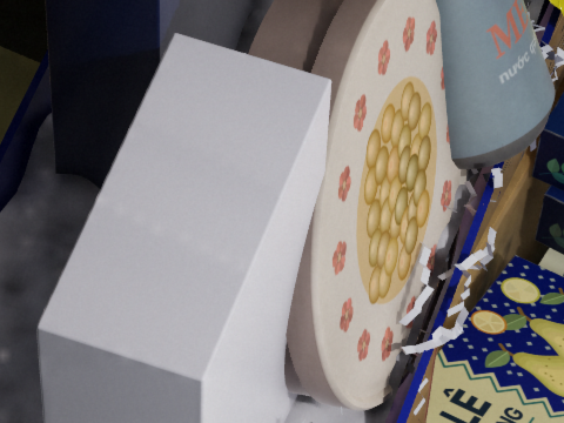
Question: Is the separation between pixel <440, 61> and the camera under 210 centimetres? (Y/N)
Answer: Y

Question: How far does the camera sit from pixel <15, 108>?
Answer: 126.8 centimetres

Question: Quick one: how much further out is pixel <8, 156> than pixel <189, 349>?
Answer: 23.3 centimetres

